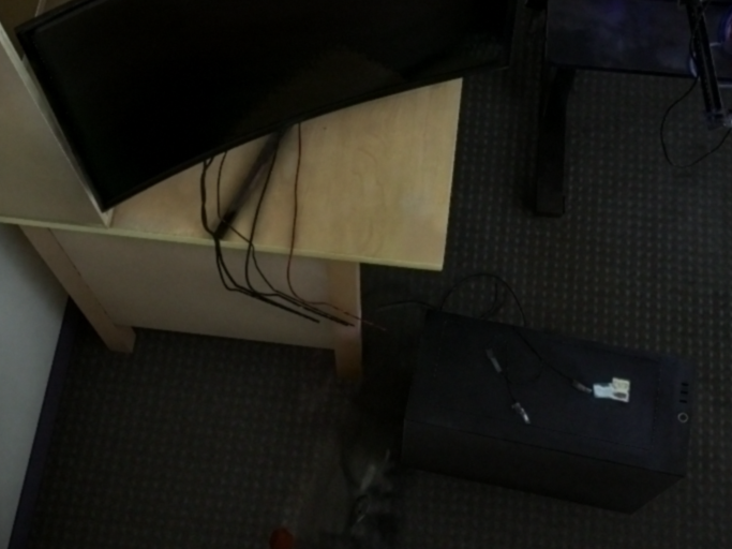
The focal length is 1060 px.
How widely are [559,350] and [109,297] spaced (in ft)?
3.04

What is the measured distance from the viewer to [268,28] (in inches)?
61.44

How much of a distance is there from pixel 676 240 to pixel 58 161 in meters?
1.63

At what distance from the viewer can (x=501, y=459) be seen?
2.15 m

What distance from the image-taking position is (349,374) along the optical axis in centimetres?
249.7

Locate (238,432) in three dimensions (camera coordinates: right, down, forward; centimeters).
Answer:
(-29.8, 36.9, 247.7)

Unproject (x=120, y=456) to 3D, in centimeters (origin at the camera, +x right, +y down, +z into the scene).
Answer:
(-56.9, 42.1, 245.7)

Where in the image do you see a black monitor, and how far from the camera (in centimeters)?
(124, 112), 155.0 centimeters

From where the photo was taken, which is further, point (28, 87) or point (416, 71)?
point (416, 71)

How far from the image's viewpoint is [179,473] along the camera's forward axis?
8.011ft

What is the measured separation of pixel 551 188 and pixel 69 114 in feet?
4.72

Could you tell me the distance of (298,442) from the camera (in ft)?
8.10

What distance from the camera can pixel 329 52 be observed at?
1.66 meters

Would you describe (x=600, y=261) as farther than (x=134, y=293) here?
Yes

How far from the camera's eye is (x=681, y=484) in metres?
2.43

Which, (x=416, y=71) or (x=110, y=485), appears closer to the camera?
(x=416, y=71)

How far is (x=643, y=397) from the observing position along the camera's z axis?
203.1 cm

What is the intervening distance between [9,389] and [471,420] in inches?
37.70
